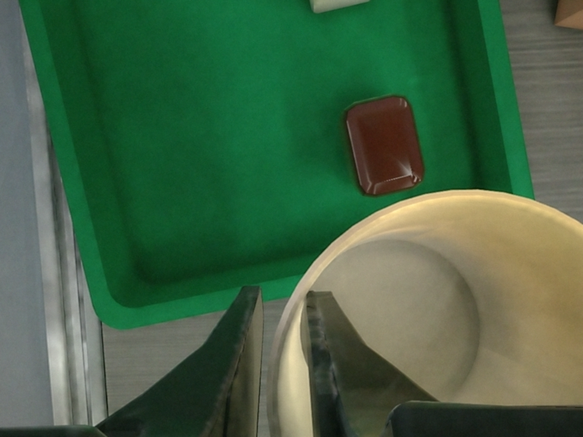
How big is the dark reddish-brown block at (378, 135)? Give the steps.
Real size ≈ 5.1 cm
Edge pixels: (370, 97), (392, 194)
Size in the image = sqrt((392 - 370)^2 + (194 - 97)^2) = 99 px
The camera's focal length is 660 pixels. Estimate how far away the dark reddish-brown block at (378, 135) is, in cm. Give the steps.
Depth = focal length * real size / size in the image = 660 * 5.1 / 99 = 34.0 cm
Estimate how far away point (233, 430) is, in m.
0.093
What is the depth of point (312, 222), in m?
0.418
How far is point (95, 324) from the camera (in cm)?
44.3
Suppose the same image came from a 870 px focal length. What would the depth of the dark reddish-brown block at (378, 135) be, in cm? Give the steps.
Depth = focal length * real size / size in the image = 870 * 5.1 / 99 = 44.8 cm
